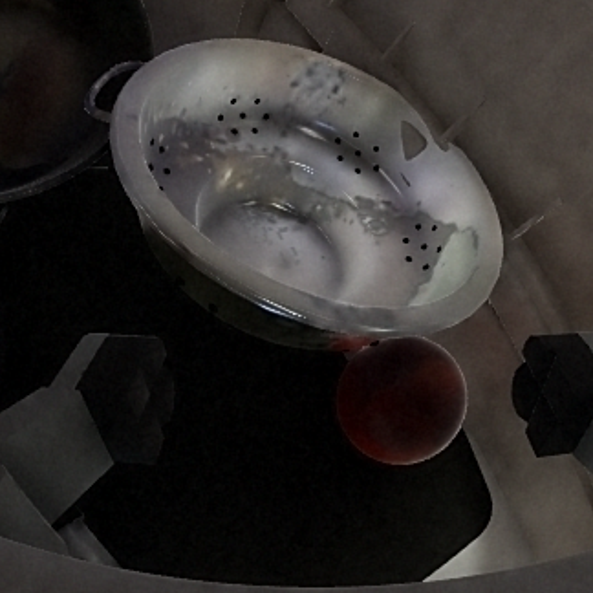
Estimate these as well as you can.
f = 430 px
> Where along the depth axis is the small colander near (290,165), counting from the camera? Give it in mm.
137
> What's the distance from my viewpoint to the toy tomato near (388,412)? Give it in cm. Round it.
10
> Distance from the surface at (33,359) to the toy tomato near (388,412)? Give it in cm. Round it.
10
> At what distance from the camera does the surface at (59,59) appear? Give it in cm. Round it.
10
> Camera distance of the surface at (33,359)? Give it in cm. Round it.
11
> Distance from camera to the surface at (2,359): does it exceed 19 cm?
no
